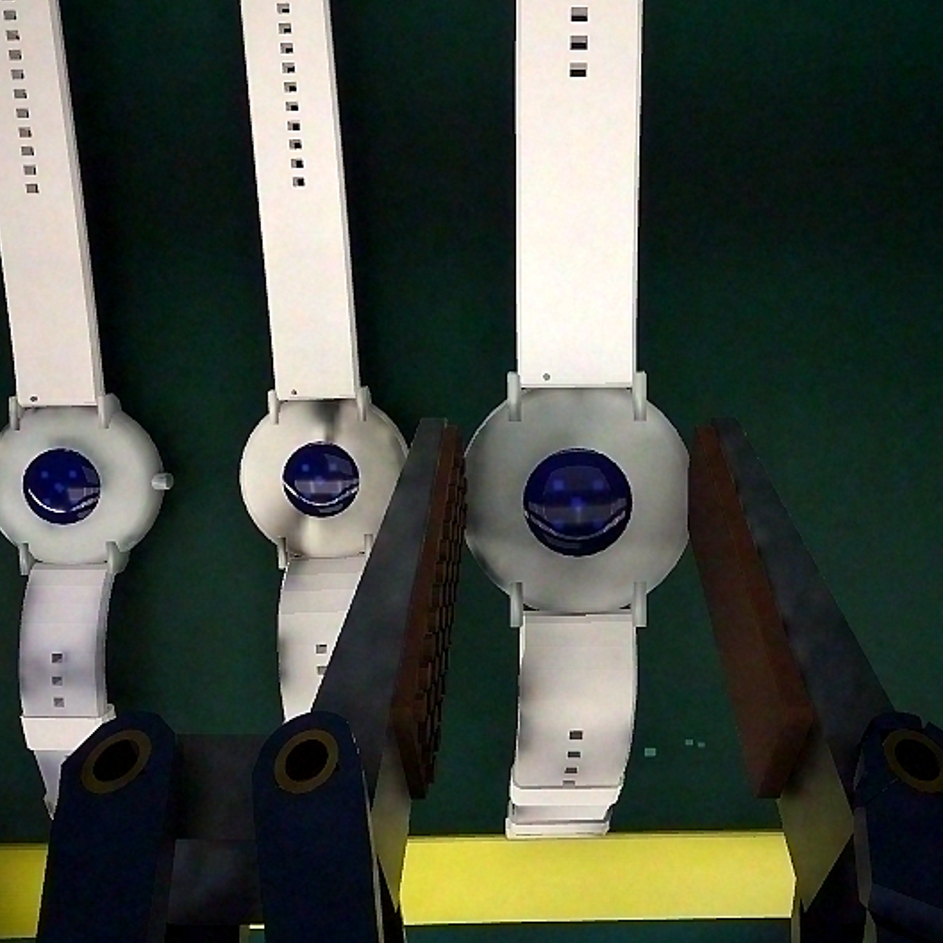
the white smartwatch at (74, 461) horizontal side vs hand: left
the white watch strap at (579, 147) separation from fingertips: 2.2 inches
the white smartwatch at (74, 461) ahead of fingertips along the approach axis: 1.5 inches
